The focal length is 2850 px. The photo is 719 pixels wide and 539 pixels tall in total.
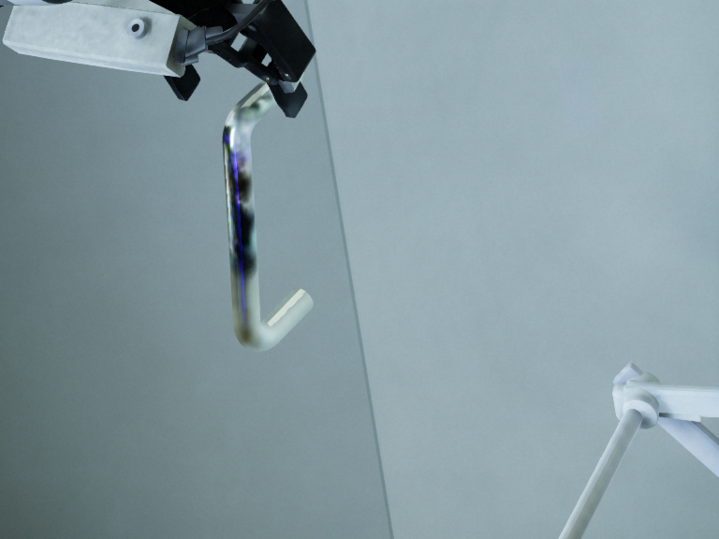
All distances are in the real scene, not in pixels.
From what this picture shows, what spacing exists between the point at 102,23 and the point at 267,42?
120 millimetres

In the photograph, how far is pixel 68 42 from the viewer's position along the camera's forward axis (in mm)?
1788

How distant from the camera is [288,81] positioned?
1883 mm

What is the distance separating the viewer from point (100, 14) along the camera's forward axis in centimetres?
178.1

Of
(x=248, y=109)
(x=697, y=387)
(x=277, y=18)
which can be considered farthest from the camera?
(x=248, y=109)

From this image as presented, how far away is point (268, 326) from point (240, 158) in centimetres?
15.0

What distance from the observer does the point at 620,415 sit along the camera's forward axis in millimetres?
1742

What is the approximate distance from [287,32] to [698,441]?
37.8cm

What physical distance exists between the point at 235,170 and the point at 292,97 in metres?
0.204

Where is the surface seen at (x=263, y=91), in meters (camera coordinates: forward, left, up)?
(2.105, 0.071, 0.132)

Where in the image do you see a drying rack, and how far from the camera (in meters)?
[638,408], 1.722 meters

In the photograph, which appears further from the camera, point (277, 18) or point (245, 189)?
point (245, 189)

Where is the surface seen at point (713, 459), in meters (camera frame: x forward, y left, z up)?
(1.750, -0.218, -0.117)

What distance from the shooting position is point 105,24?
177.7 centimetres

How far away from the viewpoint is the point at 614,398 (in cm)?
174.0

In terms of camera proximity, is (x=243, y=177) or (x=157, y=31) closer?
(x=157, y=31)

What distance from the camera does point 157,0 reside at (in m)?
1.822

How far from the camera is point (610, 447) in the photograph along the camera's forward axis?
168.3 cm
